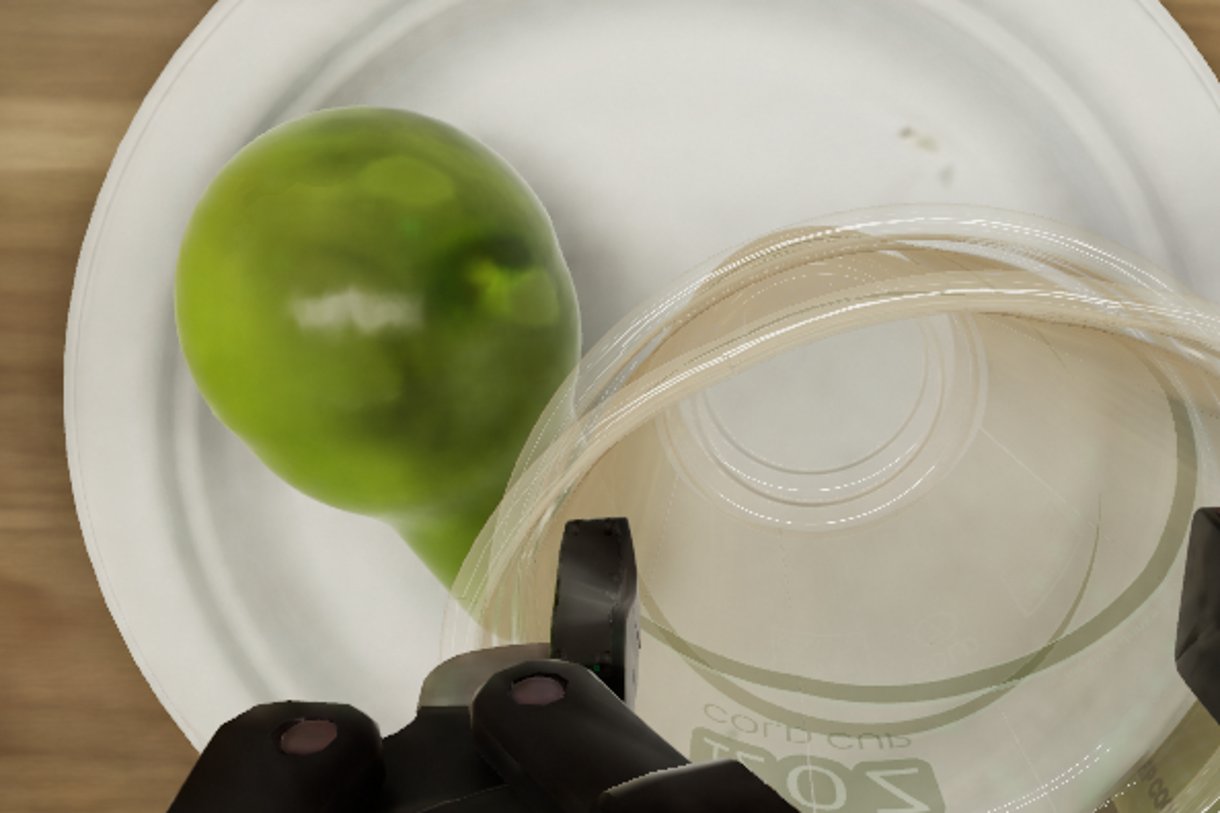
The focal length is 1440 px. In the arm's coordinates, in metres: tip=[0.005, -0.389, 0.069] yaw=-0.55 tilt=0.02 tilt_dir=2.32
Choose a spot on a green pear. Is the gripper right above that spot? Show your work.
Green pear: at (401, 308)
Where the gripper would land: (827, 385)
Gap right in the picture: about -0.064 m
Gap up in the picture: about 0.022 m
Picture right, in the arm's axes = (cos(yaw), sin(yaw)) = (cos(-0.55), sin(-0.55)) = (0.853, -0.523)
Picture up, in the arm's axes = (-sin(yaw), cos(yaw)) = (0.523, 0.853)
Move = gap right * picture right + gap up * picture up = -0.064 * (0.853, -0.523) + 0.022 * (0.523, 0.853) = (-0.043, 0.052) m
New position = tip + move = (0.005, -0.389) + (-0.043, 0.052) = (-0.038, -0.337) m
Length of the move = sqrt((-0.043)^2 + 0.052^2) = 0.067 m
Lined up (within 0.02 m)? 0.067 >= 0.02, so no
